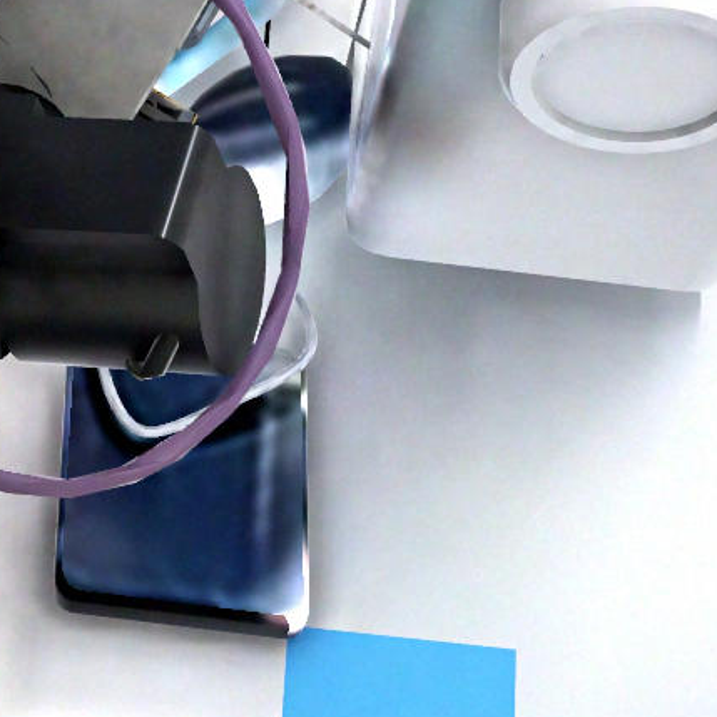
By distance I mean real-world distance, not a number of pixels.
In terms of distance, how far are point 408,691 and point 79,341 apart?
18.0 centimetres

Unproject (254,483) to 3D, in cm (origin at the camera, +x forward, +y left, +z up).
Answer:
(79.2, 3.2, -3.9)

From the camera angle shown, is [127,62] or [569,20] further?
[127,62]

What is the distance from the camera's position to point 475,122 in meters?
0.759

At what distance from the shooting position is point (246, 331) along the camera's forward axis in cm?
69.1

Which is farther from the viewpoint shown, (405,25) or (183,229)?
(405,25)

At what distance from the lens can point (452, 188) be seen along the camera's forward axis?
792mm

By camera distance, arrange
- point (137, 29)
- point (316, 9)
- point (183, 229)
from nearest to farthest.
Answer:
point (183, 229) < point (137, 29) < point (316, 9)

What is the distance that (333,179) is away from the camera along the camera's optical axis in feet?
2.785

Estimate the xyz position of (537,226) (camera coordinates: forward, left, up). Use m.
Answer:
(0.810, -0.057, 0.042)

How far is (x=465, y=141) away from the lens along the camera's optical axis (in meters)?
0.768

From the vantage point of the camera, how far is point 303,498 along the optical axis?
2.600 feet

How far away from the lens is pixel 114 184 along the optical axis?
0.646 m

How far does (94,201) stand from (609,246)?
9.03 inches

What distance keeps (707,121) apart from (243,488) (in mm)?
189

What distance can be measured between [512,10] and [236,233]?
0.097 meters

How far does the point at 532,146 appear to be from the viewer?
769 millimetres
